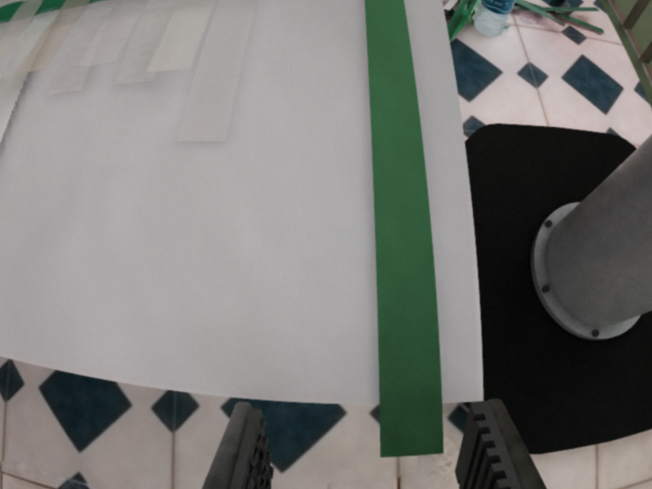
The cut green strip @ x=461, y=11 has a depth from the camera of 78.3 cm.
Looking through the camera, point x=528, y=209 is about 60.1 cm away.
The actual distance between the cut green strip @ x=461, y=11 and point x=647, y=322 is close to 68.7 cm.
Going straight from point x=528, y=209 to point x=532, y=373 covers 24.0 cm.
